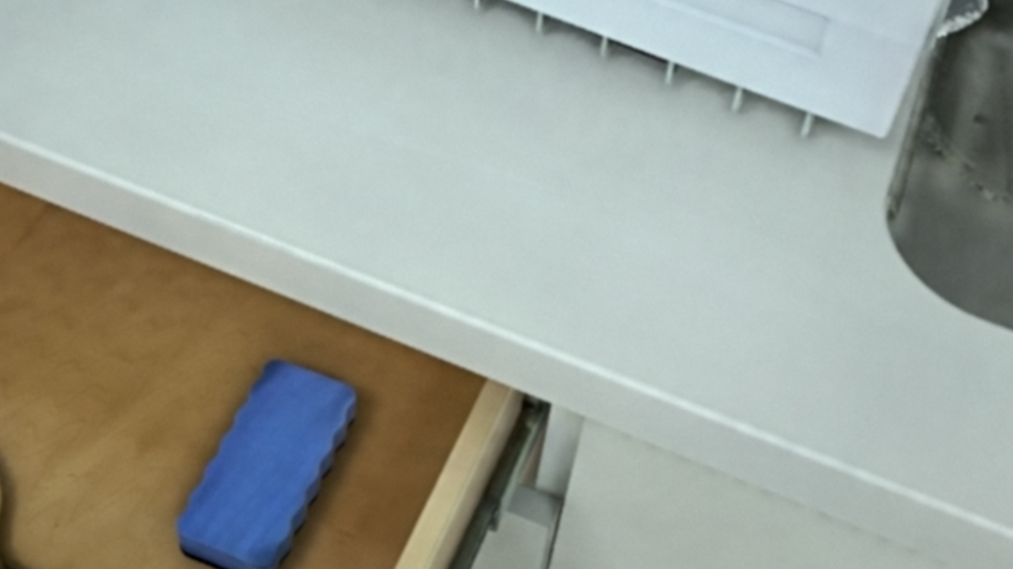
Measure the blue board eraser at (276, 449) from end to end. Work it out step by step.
True span ≈ 10.8 cm
Edge pixels: (217, 568), (315, 373)
Span in the image = √((315 − 217)² + (568 − 373)²) = 218 px
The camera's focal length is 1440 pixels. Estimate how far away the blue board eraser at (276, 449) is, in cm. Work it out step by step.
Distance = focal length × true span / span in the image = 1440 × 10.8 / 218 = 71.3 cm
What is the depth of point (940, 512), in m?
0.569
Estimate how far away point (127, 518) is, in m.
0.717
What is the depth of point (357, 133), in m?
0.682
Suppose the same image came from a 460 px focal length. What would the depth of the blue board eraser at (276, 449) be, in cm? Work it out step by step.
Distance = focal length × true span / span in the image = 460 × 10.8 / 218 = 22.8 cm
